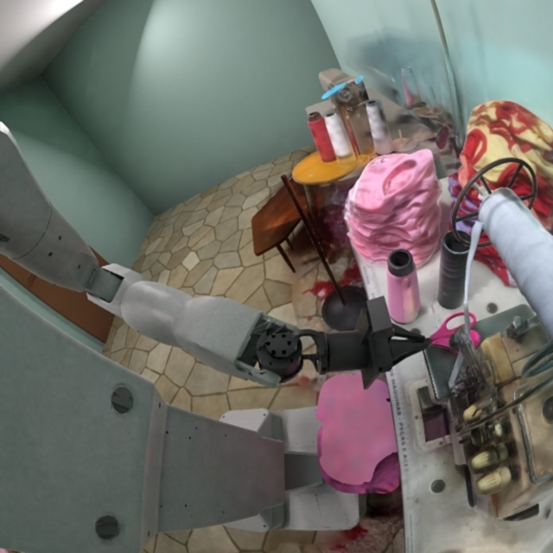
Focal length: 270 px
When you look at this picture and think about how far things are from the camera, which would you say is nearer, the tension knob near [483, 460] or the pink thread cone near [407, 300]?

tension knob

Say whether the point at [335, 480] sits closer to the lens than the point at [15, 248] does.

no

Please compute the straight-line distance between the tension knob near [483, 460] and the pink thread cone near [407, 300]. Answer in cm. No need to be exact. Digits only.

31

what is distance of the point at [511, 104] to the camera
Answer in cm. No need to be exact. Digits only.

33

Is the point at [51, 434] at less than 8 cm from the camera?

no

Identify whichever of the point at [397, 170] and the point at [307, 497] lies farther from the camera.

point at [307, 497]

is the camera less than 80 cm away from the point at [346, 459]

yes

